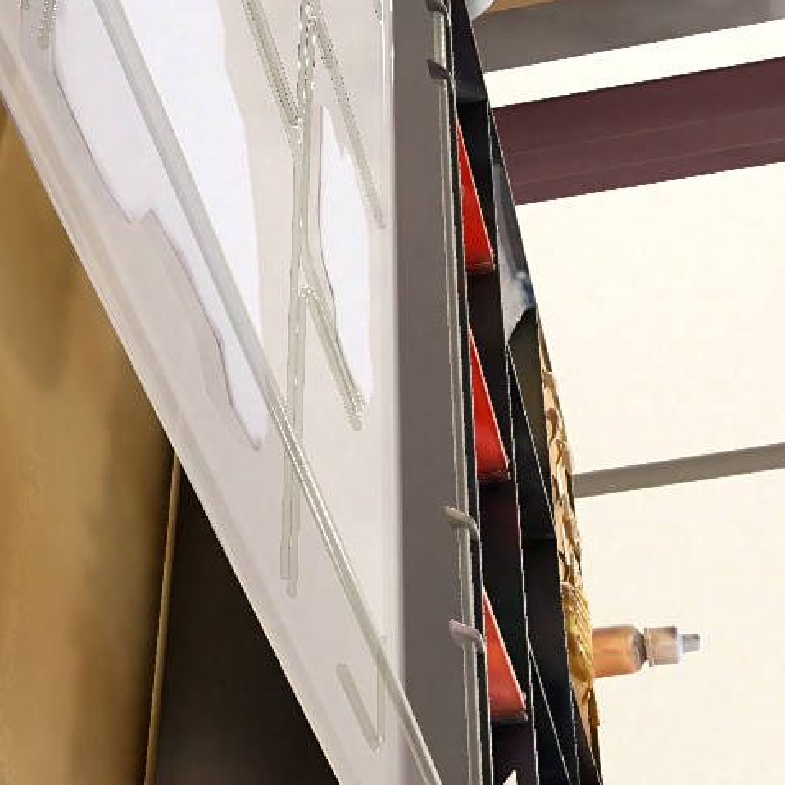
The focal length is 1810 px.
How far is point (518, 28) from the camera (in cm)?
194.7
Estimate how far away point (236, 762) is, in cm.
25.4
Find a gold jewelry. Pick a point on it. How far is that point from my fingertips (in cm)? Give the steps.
Where the fingertips would meet: at (293, 372), depth ≈ 8.9 cm
Gold jewelry: at (572, 615), depth ≈ 40.1 cm
Ahead = object depth - fingertip depth = 40.1 - 8.9 = 31.2 cm
Right of the fingertips ≈ 6.9 cm
Down from the fingertips ≈ 6.4 cm
Straight-line distance = sqrt(ahead^2 + right^2 + down^2) = sqrt(31.2^2 + 6.9^2 + 6.4^2) = 32.6 cm
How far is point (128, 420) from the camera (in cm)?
28.2
